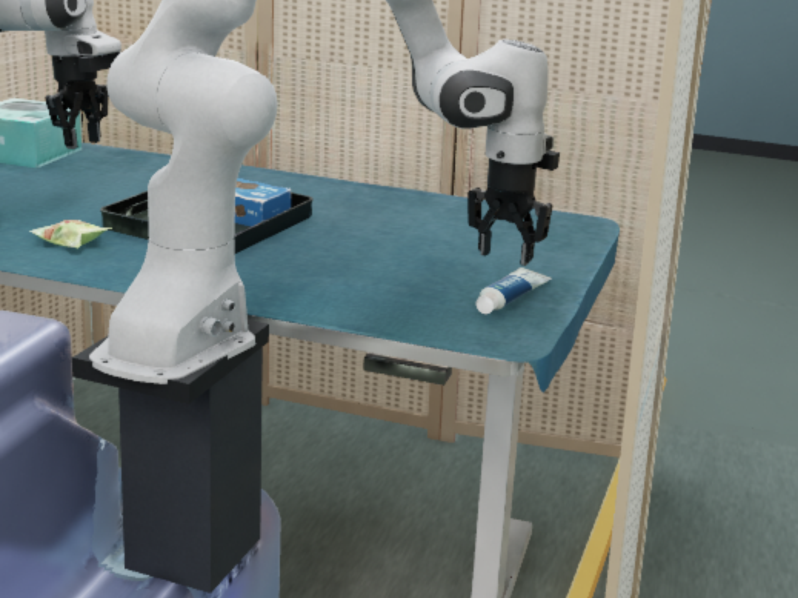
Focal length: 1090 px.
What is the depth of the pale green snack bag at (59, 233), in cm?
176.5
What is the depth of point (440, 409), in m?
2.698
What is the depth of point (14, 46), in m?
2.512
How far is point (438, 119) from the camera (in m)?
2.492
